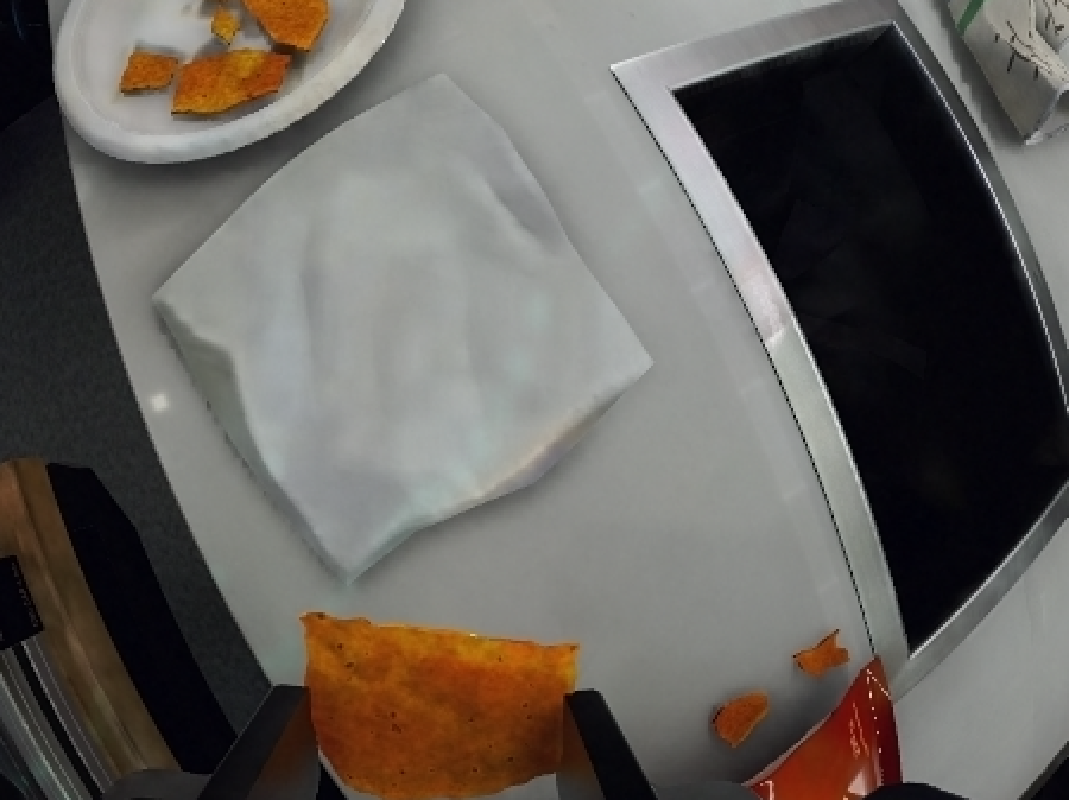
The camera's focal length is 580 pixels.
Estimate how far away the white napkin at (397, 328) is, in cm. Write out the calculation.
Real span ≈ 12.5 cm
Edges: (230, 437), (560, 224)
Span in the image = sqrt((560 - 230)^2 + (437 - 224)^2) = 393 px
Distance = focal length * real span / span in the image = 580 * 12.5 / 393 = 18.4 cm
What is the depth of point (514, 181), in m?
0.185
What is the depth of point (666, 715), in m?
0.166
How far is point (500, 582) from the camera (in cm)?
17.3
